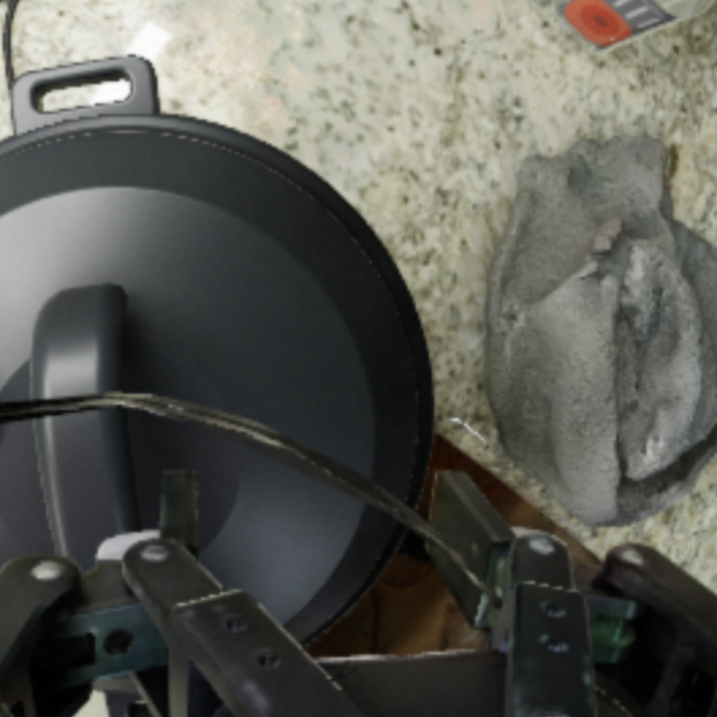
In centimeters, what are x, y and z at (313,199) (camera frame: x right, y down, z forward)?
(-1.7, -6.5, 28.2)

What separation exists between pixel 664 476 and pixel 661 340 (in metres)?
0.12

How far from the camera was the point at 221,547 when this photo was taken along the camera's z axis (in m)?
0.26

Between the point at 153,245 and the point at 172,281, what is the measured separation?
0.01 metres

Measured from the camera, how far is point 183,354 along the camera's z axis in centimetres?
24.6

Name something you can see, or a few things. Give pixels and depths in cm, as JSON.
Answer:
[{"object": "gray towel", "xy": [664, 343], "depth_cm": 49.8}]

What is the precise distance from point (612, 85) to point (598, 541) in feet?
1.28

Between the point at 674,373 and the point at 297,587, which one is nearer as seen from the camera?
the point at 297,587

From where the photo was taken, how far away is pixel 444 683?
0.09m

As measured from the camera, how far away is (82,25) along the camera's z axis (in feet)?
1.44

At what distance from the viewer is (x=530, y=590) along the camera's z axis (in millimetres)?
103

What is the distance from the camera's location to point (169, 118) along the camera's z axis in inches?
10.79

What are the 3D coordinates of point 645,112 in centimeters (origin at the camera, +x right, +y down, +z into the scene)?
(24.8, -21.0, 54.1)

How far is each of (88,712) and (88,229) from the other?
1.553 feet

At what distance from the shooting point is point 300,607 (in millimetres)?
281

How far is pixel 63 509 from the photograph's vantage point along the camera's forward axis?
0.644 ft

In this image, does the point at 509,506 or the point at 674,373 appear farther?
the point at 509,506
